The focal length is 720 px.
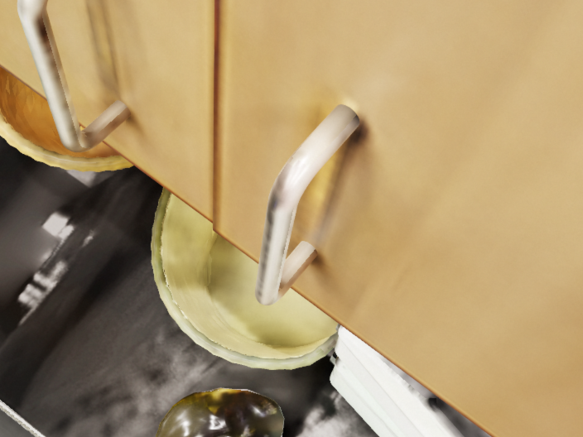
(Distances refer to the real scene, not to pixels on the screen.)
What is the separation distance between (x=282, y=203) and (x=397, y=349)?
0.461 feet

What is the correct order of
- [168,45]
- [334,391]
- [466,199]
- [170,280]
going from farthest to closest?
[334,391] > [170,280] > [168,45] > [466,199]

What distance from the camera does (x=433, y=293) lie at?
26.4 centimetres

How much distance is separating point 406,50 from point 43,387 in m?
0.411

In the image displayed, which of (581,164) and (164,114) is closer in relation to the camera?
(581,164)

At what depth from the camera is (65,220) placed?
22.06 inches

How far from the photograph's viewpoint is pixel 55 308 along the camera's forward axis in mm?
528

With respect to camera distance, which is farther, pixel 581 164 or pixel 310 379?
pixel 310 379

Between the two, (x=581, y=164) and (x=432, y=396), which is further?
(x=432, y=396)

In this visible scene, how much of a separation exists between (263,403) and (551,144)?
0.371 meters

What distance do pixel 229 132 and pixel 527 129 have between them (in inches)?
5.04

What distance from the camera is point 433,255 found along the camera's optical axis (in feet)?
0.804

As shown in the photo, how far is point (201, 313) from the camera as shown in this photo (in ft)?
1.660

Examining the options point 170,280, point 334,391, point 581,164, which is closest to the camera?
point 581,164

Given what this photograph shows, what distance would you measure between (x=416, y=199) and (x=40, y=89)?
236 mm

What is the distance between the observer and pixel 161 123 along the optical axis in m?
0.313

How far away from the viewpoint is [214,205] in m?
0.336

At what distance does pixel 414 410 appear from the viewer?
401mm

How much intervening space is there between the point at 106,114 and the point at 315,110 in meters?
0.130

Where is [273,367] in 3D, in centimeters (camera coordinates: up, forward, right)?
(-9.5, 45.7, -1.1)

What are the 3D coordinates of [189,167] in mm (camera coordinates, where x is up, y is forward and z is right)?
(23, 329, -47)

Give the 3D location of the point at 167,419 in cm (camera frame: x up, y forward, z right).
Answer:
(-13.8, 49.4, -8.5)

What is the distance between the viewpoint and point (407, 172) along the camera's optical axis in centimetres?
22.0
